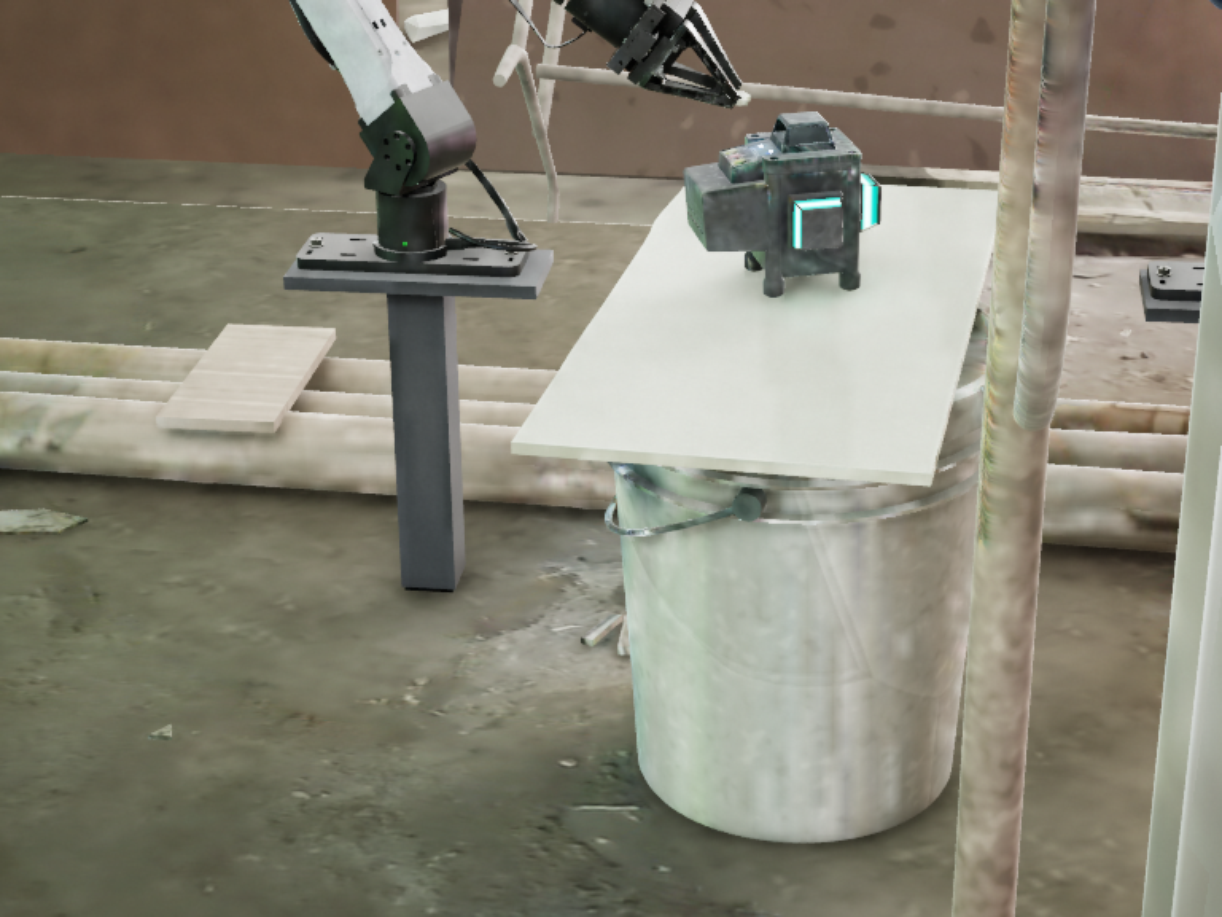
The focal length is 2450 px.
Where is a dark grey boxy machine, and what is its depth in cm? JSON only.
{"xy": [815, 174], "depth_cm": 186.7}
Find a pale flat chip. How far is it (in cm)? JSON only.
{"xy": [35, 526], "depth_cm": 240.0}
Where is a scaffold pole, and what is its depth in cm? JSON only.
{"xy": [1003, 572], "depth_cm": 159.0}
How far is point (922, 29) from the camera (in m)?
3.298
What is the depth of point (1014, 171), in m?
1.485
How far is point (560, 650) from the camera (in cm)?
217.0
